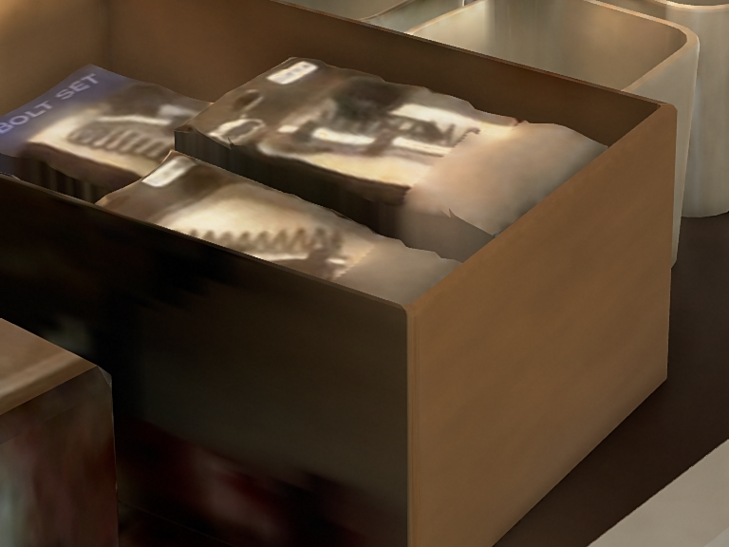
Between point column 140, row 252 and point column 401, row 40, what's closest to the camera?
1. point column 140, row 252 2. point column 401, row 40
=> 1
distance camera point column 11, row 330
1. 1.930 m 2. 1.113 m 3. 0.642 m 4. 0.370 m
=> 3
camera to point column 406, row 515 distance pls
1. 2.104 m 2. 0.639 m 3. 1.159 m 4. 3.820 m
=> 2
Tell me how far into the scene point column 435, row 423 sits, measured from the camera.
1. 1.123 m 2. 0.360 m 3. 0.636 m
=> 3
Depth reading at point column 151, row 262?
1. 1.847 m 2. 1.106 m 3. 0.662 m 4. 0.396 m
=> 3
Guess how far point column 54, row 216 is from the lens.
1. 1.049 m 2. 0.677 m 3. 0.437 m
=> 2
Compute the norm of the vector from point column 401, row 40 to point column 140, row 252.
1. 0.063 m 2. 0.029 m 3. 0.137 m 4. 0.297 m
=> 3
Distance from point column 406, row 515 to point column 151, row 262?
1. 0.265 m 2. 0.048 m 3. 0.085 m 4. 0.150 m
=> 3
